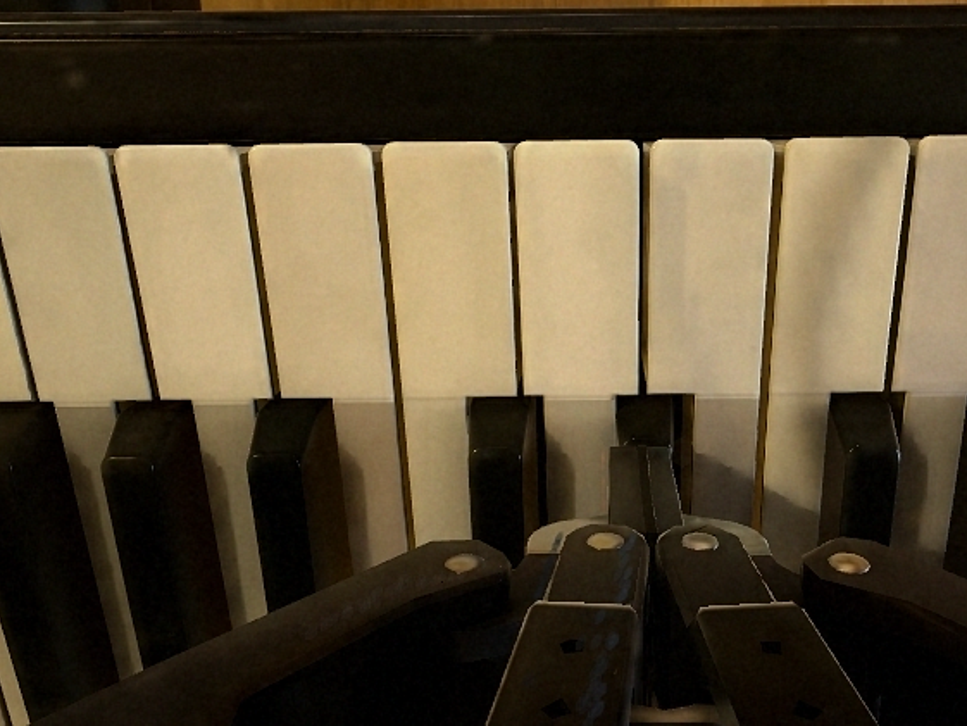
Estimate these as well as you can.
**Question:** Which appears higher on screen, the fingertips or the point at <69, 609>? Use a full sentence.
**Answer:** The fingertips are higher in the photo.

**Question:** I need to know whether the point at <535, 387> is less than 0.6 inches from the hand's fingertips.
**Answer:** no

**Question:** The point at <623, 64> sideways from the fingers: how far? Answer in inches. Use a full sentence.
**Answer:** The off-center distance of the point at <623, 64> from the gripper centerline is 0.1 inches to the left.

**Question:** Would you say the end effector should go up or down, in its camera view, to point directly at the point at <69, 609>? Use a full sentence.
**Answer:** Going by the hand-eye camera, the hand must shift toward the point at <69, 609> down.

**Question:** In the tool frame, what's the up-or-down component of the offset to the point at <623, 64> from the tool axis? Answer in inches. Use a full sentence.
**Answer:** The vertical component of the point at <623, 64>'s offset from the gripper axis, in the wrist image, is 3.2 inches up.

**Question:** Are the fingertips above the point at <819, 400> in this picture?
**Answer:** No.

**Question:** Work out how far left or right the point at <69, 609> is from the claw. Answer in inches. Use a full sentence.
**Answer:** The horizontal offset in the image from the tool tip to the point at <69, 609> is 4.6 inches to the left.

